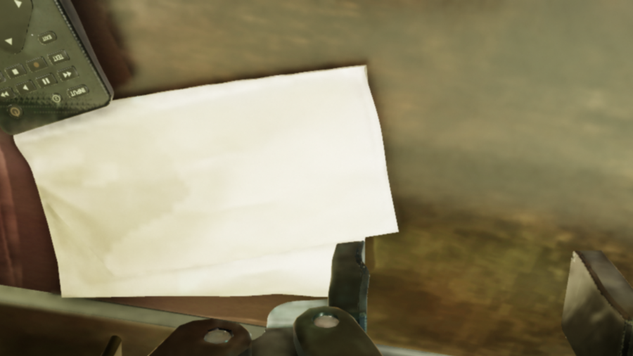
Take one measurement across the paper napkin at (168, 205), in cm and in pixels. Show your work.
Physical size ≈ 17.5 cm
Opposite edges: (47, 225), (386, 171)
Size in the image = √((386 − 47)² + (225 − 171)²) = 343 px
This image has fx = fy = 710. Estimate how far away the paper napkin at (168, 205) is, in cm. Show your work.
Depth = focal length × physical size ÷ size in the image = 710 × 17.5 ÷ 343 = 36.2 cm
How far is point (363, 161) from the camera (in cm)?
33.9
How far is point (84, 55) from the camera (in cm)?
30.0
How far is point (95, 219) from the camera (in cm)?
36.1
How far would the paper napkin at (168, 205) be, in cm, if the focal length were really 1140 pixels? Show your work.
Depth = focal length × physical size ÷ size in the image = 1140 × 17.5 ÷ 343 = 58.2 cm
